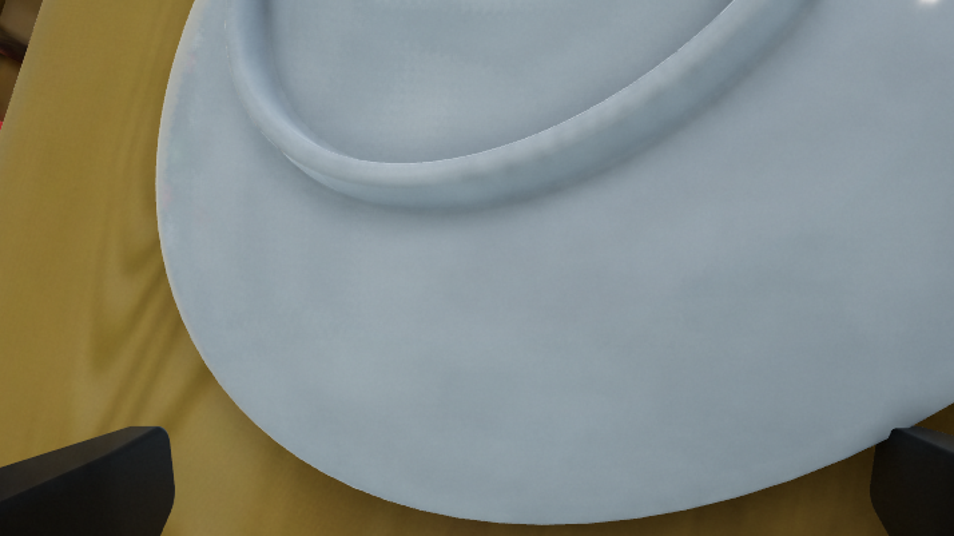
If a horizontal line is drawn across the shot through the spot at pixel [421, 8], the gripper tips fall below it.
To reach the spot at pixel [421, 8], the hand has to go left.
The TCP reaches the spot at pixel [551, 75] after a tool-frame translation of 0 inches to the right, 2 inches up and 1 inch forward.
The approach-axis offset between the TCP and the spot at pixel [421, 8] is 2 inches.
